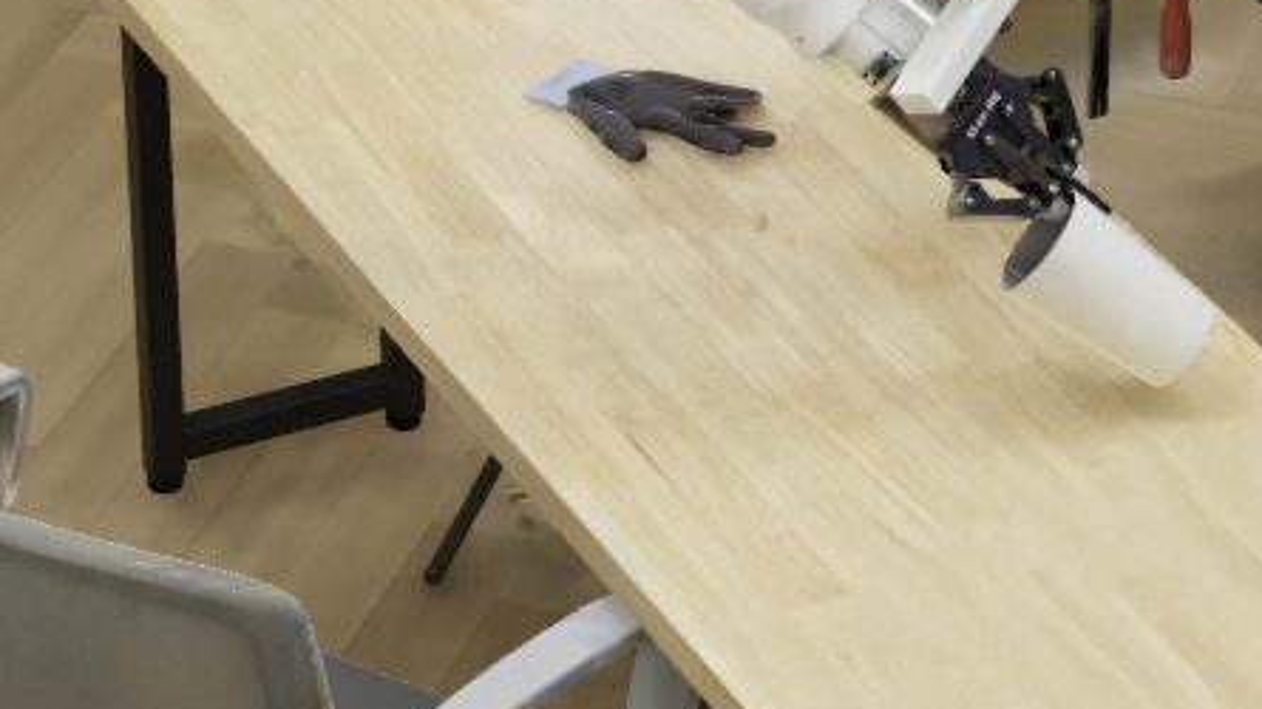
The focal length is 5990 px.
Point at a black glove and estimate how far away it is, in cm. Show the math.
Position in the image: (636, 103)
Edges: (530, 100), (773, 133)
Size in pixels = √((773 − 530)² + (133 − 100)²) = 245 px
Actual size ≈ 18.7 cm
Depth = focal length × actual size / size in pixels = 5990 × 18.7 / 245 = 457.2 cm
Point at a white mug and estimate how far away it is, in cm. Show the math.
Position in the image: (1090, 279)
Edges: (1023, 229), (1193, 356)
Size in pixels = √((1193 − 1023)² + (356 − 229)²) = 212 px
Actual size ≈ 14.7 cm
Depth = focal length × actual size / size in pixels = 5990 × 14.7 / 212 = 415.3 cm
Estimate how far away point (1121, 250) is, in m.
3.989
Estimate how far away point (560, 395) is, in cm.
405.4
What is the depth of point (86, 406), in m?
5.283
